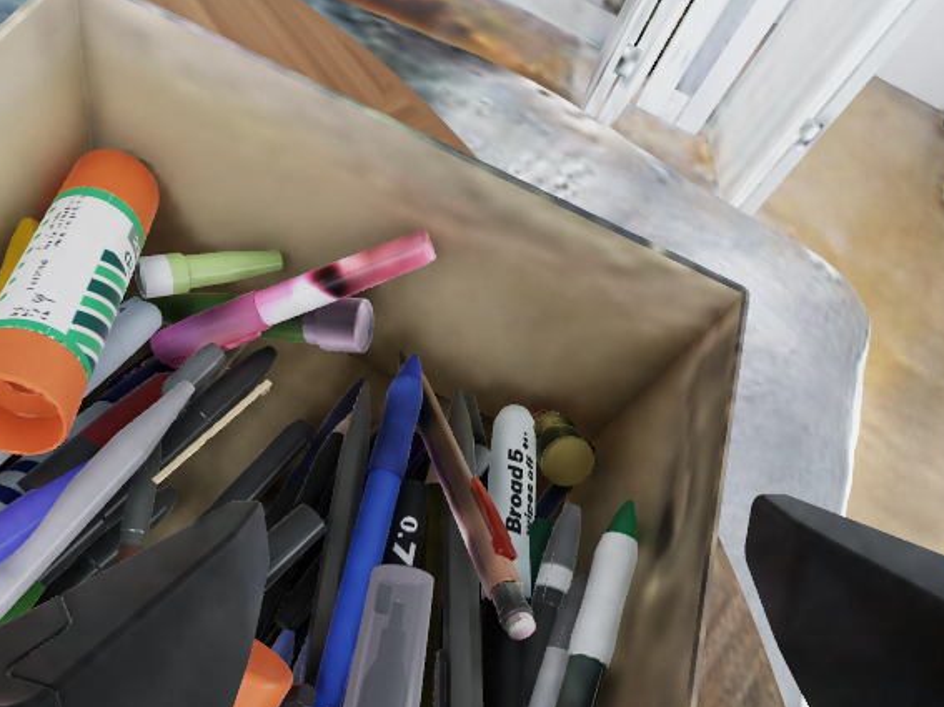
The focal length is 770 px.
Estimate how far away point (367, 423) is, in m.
0.232
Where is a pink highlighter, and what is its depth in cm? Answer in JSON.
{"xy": [333, 283], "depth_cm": 22.6}
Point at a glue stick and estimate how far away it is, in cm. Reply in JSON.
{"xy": [92, 242], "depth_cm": 20.2}
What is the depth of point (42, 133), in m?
0.212
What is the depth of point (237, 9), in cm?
36.3
